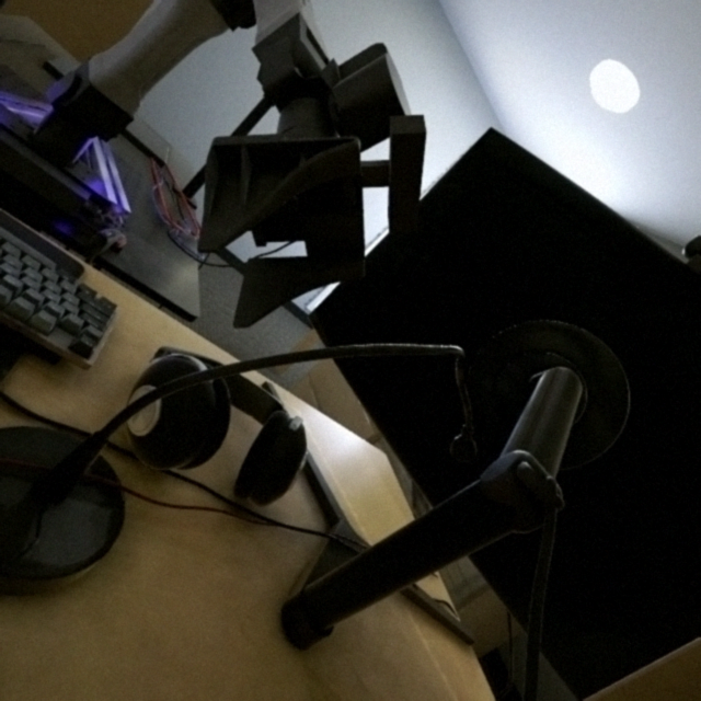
I need to know which of the headphones at (175, 443) and the black cable at (546, 560) is farther from the camera. -> headphones
The black desktop microphone at (78, 500) — depth, in cm? Just the number. -> 30.2
Between the spot at pixel (387, 273) and the spot at pixel (506, 420), which is further from where the shot was taken? -> spot at pixel (387, 273)
Find the depth of the spot at pixel (303, 696). (in cm) Just the number. -> 35.9
Could you check which is nearer to the camera, the spot at pixel (265, 485) or the spot at pixel (380, 161)? -> spot at pixel (380, 161)
Give me the depth of the spot at pixel (299, 239). (in cm) Just the number. -> 36.4
From where this photo was taken, how far away is the spot at pixel (451, 205), in cm? Just the number. -> 63.0
